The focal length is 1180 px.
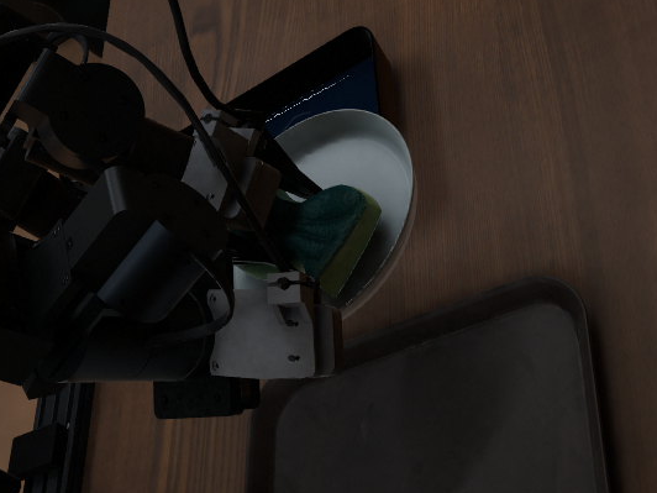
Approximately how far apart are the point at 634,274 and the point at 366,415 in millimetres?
227

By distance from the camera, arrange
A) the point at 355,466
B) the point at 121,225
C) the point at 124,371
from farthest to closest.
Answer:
the point at 355,466 > the point at 124,371 > the point at 121,225

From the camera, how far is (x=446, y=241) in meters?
0.924

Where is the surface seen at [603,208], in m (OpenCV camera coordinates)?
(0.196, -0.027, 0.843)

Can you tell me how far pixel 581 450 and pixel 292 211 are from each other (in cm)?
25.2

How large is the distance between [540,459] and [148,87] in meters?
0.707

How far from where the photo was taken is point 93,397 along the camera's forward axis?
1.114 metres

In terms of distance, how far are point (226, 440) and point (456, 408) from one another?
8.91 inches

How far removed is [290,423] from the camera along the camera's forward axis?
935mm

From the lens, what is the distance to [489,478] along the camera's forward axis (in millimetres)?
794

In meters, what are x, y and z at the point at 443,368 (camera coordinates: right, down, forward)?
(0.084, 0.090, 0.863)

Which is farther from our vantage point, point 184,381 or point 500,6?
point 500,6

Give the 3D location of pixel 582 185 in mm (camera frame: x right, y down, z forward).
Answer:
(186, -44, 865)

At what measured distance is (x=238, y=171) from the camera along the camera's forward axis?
2.402ft

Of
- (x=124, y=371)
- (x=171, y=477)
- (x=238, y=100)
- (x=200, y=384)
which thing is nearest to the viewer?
(x=124, y=371)

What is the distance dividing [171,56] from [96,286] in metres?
0.726

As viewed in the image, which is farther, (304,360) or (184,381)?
(184,381)

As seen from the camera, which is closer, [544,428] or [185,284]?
[185,284]

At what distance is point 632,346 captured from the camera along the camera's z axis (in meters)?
0.775

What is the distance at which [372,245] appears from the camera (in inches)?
31.98

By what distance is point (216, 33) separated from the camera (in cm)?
127.4

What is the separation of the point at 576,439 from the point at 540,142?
0.822 ft

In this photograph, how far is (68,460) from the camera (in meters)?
1.064
